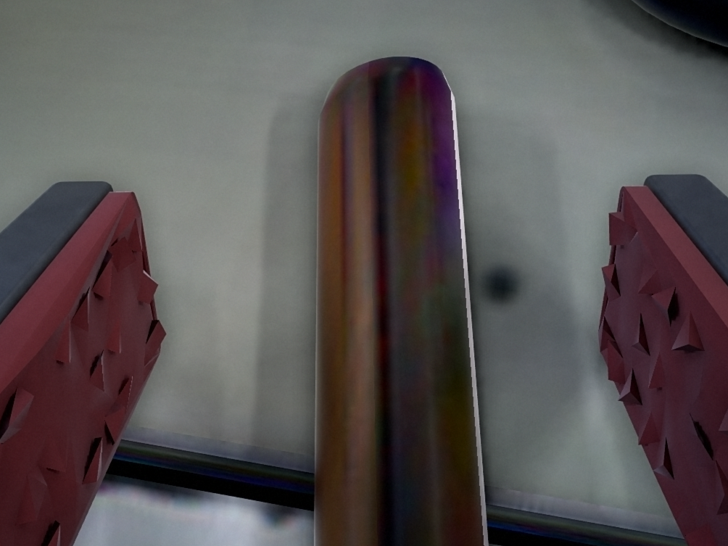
the brown handled awl seen at (385, 201) depth: 2.9 inches.
est. distance the brown handled awl seen at (385, 201) to the black scissors seen at (724, 27): 1.9 inches.
camera range to the point at (545, 433): 3.1 inches.
the point at (478, 326) z distance from camera: 3.3 inches.
depth at the black scissors seen at (724, 27): 3.6 inches.
nearer of the point at (98, 170) and the point at (642, 254): The point at (642, 254).
distance from camera to the point at (180, 517): 3.0 inches.
